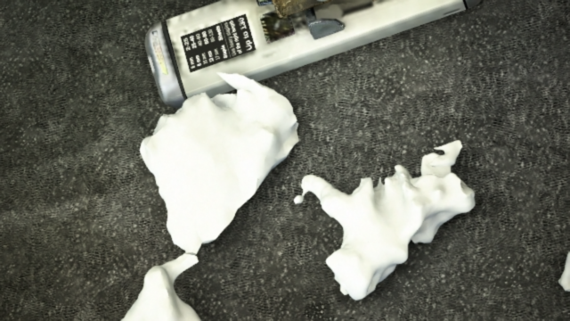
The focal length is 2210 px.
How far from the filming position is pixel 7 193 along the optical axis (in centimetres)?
203.6

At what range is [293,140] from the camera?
197.7cm

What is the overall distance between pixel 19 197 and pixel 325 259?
300 millimetres

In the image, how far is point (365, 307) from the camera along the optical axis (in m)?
1.91

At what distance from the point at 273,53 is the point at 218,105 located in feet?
0.23

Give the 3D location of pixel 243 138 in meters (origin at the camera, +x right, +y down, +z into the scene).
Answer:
(-0.037, -0.019, 1.954)

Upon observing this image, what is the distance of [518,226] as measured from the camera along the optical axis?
6.257 feet

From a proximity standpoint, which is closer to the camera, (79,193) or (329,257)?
(329,257)

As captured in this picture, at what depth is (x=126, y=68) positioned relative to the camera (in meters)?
2.06

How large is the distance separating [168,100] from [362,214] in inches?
9.67

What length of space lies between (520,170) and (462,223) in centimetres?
6.9

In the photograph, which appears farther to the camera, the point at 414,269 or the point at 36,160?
the point at 36,160

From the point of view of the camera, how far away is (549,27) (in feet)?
6.47

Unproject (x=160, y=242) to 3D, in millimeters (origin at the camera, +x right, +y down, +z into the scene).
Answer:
(-111, 74, 1980)

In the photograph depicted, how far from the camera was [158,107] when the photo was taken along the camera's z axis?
6.667ft

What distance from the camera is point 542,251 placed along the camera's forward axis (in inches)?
74.56
